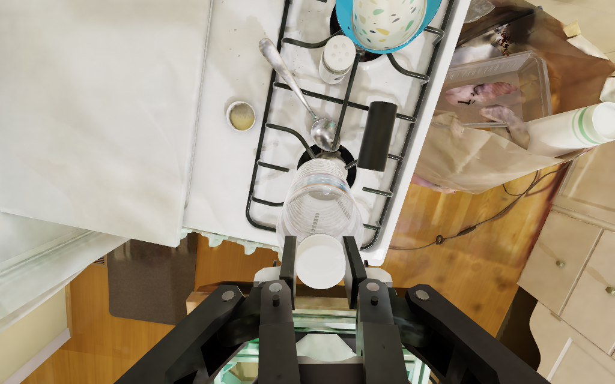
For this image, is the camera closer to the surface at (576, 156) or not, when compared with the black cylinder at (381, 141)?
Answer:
nope
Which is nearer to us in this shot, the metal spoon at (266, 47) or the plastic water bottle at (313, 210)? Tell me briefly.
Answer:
The plastic water bottle is closer.
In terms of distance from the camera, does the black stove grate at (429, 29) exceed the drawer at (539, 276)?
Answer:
nope
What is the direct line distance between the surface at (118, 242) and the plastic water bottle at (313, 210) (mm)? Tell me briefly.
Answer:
765 millimeters or so.
